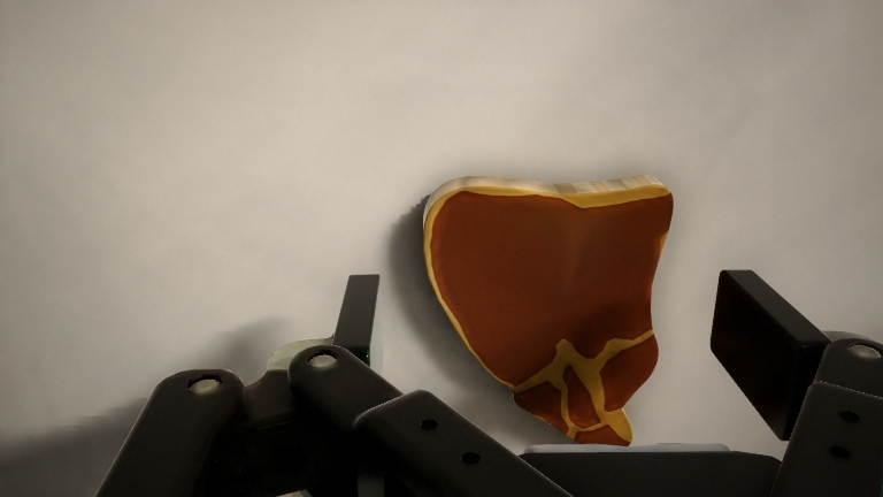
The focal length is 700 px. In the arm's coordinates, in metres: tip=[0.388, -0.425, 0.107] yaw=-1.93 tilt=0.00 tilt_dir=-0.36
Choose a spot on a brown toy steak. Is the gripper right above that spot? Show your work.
Brown toy steak: at (566, 267)
Where the gripper would land: (534, 277)
Error right in the picture ≈ 0.008 m
Error up in the picture ≈ 0.003 m
Picture right, in the arm's axes = (cos(yaw), sin(yaw)) = (cos(-1.93), sin(-1.93)) = (-0.352, -0.936)
Picture up, in the arm's axes = (-sin(yaw), cos(yaw)) = (0.936, -0.352)
Move = error right × picture right + error up × picture up = 0.008 × (-0.352, -0.936) + 0.003 × (0.936, -0.352) = (0.000, -0.009) m
Target = tip + move = (0.388, -0.425) + (0.000, -0.009) = (0.388, -0.434) m
Distance to move = √(0.000² + (-0.009)²) = 0.009 m
Lined up (within 0.02 m)? 0.009 < 0.02, so yes
